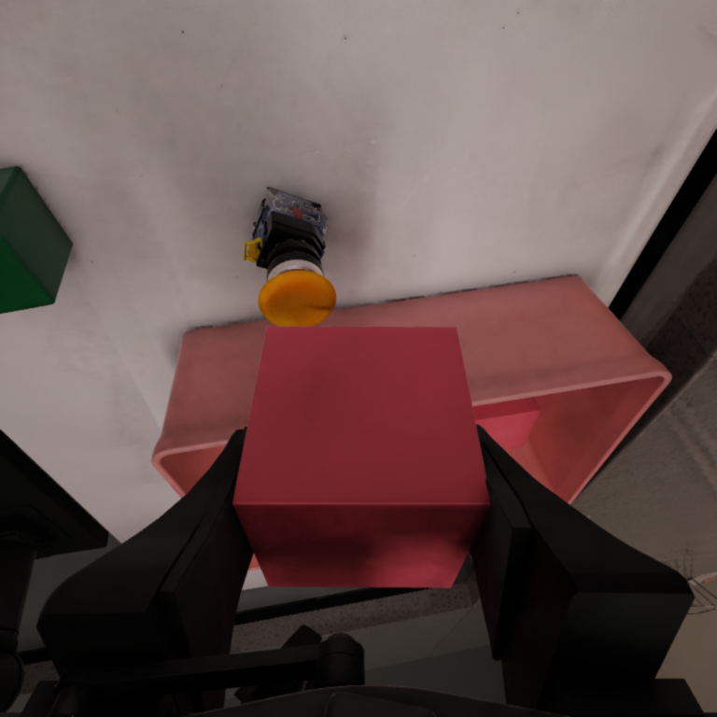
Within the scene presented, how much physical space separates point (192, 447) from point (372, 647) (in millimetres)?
897

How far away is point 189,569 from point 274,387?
5.6cm

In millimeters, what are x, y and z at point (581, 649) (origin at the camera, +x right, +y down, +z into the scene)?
(37, 48, 80)

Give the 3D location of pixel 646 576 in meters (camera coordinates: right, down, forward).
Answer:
(0.046, 0.035, 0.076)

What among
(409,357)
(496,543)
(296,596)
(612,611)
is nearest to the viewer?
(612,611)

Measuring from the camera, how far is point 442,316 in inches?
13.04

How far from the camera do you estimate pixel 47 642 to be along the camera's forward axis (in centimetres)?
7.7

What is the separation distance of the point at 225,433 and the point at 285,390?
15.1 centimetres

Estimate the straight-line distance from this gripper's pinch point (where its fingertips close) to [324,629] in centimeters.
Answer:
76.3

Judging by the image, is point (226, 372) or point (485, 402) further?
point (226, 372)

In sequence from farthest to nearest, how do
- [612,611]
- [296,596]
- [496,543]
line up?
[296,596] → [496,543] → [612,611]

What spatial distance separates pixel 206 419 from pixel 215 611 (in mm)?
187

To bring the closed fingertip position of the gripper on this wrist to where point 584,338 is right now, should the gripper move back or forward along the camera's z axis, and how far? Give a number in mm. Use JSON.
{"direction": "forward", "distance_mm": 159}

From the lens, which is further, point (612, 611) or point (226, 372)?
point (226, 372)

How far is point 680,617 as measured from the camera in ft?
0.249

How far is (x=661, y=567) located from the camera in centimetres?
7.9

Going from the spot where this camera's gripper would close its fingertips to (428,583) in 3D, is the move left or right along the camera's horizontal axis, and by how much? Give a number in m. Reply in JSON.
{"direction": "right", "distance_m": 0.021}

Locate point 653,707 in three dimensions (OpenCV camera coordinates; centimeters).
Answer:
(4.8, 5.7, 7.9)

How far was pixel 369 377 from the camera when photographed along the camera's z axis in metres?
0.135

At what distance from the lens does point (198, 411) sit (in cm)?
28.3

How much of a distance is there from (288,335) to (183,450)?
15.1 cm

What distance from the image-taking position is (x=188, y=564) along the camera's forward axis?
8.5cm

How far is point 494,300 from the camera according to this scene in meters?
0.340

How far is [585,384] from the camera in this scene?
11.08 inches

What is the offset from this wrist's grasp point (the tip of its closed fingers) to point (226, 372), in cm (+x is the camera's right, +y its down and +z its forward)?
(-8.4, -2.3, 15.3)

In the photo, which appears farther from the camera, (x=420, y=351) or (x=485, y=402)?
(x=485, y=402)

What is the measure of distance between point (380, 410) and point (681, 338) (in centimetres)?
28.1
